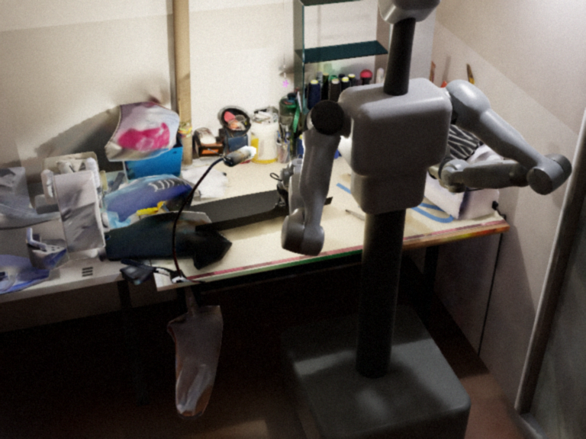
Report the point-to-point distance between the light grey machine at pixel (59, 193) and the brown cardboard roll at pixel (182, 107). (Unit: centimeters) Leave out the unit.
67
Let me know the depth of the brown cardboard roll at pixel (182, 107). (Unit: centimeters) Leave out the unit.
300
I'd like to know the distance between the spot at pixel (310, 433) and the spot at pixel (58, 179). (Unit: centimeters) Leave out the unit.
125
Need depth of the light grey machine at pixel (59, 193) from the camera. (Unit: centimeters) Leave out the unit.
253
